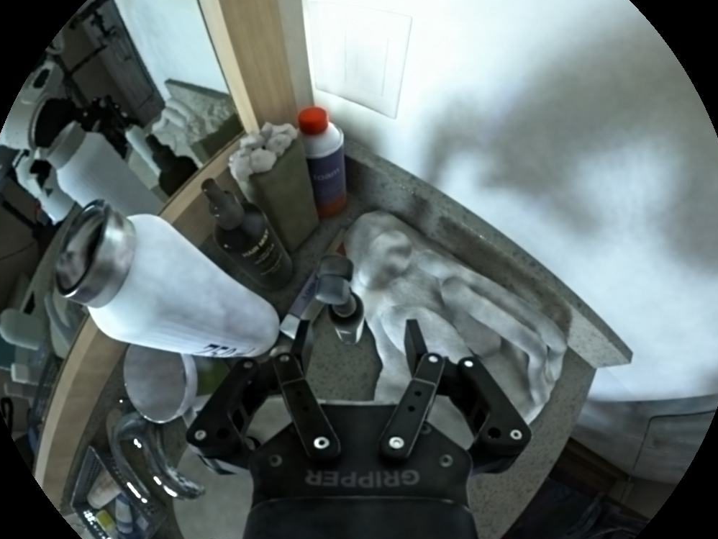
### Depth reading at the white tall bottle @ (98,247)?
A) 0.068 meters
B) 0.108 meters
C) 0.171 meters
A) 0.068 meters

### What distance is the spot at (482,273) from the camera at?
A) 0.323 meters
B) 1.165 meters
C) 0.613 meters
A) 0.323 meters

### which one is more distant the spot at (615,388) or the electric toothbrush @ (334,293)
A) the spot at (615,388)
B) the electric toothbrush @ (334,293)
A) the spot at (615,388)

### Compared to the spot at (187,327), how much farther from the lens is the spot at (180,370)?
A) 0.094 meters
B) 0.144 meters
B) 0.144 meters

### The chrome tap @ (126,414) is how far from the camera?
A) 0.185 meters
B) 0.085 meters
A) 0.185 meters

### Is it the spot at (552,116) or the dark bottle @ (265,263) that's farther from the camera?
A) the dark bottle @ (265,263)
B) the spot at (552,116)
A) the dark bottle @ (265,263)

